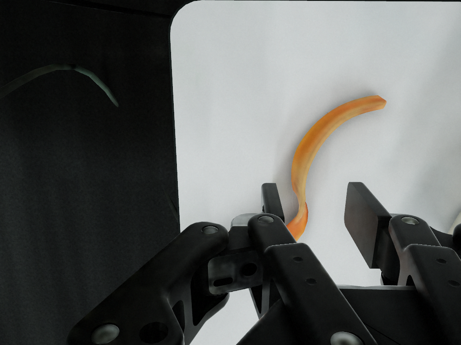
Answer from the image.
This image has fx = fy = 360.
Operator: With 1 in more along my pointing direction, would I still be short of the point at [363, 89]? Return a boolean.
Robot: True
Operator: I need the approach-axis distance from the fingertips to the point at [208, 201]. Answer in inches. Answer in a sentence.
Robot: Depth-wise, along the approach, the point at [208, 201] lies in front of the fingers by 1.6 in.
Operator: Next target the point at [425, 50]: what gripper-frame move gets the fingertips there in inches? Answer in a sentence.
Robot: I can touch the point at [425, 50] with my fingertips by moving 2.4 in right, 2.5 in up and 1.7 in forward.
Operator: how much do we translate the arm in the plane perpendicular to the gripper's axis to target the point at [363, 89]
Answer in inches. Answer in a sentence.
Robot: The lateral and vertical move bringing the gripper in line with the point at [363, 89] is 1.3 in right and 1.8 in up.
Operator: Please say if the point at [208, 201] is on the left or right of the tool. Answer in a sentence.
Robot: In the photo, the point at [208, 201] is found to the left of the gripper.
Operator: Would the jaws have to travel up or down in the wrist-cam image to be aimed directly at the point at [208, 201]? Answer in a sentence.
Robot: From the wrist cam's viewpoint, getting the tool on the point at [208, 201] means going down.
